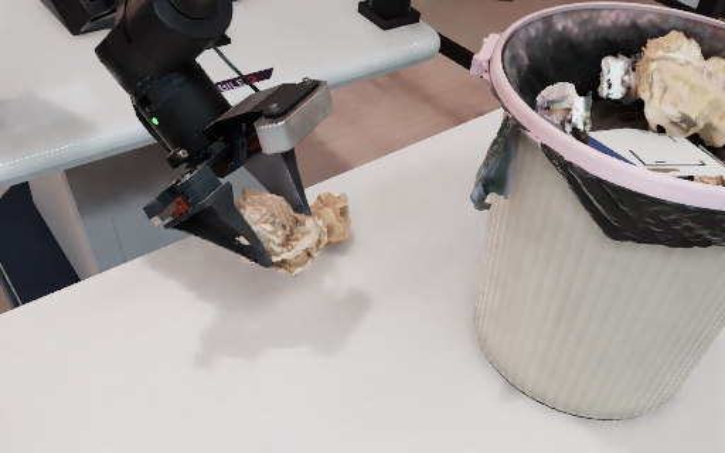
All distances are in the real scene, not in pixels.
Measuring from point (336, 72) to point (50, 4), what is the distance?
0.399 metres

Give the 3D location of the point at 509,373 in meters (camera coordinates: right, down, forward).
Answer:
(0.121, 0.121, 0.632)

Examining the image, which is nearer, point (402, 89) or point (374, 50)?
point (374, 50)

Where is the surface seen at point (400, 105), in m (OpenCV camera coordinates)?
(0.116, -0.373, 2.364)

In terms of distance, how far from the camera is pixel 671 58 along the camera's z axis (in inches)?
21.21

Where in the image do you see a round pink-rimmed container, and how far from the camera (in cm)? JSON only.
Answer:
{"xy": [562, 142], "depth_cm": 45.9}

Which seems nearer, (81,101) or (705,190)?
(705,190)

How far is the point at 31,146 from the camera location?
32.95 inches

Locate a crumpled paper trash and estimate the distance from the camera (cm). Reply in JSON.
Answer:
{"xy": [295, 255], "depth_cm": 59.9}

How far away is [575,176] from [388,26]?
0.703 metres

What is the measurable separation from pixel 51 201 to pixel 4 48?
0.547 m

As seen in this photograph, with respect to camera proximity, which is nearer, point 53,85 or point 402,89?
point 53,85

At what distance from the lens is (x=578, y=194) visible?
471 millimetres

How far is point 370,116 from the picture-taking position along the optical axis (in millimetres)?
2300

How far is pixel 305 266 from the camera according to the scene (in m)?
0.601

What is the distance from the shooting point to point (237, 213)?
0.566m

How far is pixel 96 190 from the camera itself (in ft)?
3.536

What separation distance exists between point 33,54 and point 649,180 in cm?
81.3

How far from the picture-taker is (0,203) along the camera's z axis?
65.16 inches
